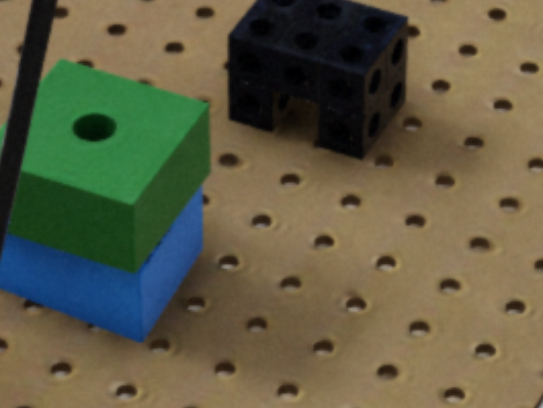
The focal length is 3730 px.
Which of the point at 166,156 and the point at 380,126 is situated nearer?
the point at 166,156

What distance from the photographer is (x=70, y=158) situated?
1.272m

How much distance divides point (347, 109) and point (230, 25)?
0.309 feet

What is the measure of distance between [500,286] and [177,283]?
0.115 m

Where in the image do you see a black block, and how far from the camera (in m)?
[267,70], 1.367 m

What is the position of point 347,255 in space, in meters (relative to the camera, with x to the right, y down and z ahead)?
(0.027, 0.018, 1.333)

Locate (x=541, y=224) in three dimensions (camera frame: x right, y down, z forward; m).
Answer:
(0.098, 0.007, 1.347)

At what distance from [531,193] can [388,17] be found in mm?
84

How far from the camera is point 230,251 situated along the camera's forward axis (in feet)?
4.380

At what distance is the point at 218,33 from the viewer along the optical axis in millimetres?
1433

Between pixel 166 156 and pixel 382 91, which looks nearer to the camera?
pixel 166 156

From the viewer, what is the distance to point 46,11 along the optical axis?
777 millimetres

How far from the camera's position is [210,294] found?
131.7cm

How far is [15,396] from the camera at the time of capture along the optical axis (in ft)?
4.186

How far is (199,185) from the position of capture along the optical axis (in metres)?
1.308

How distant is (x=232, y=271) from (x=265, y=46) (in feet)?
0.294

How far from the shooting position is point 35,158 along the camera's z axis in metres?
1.272
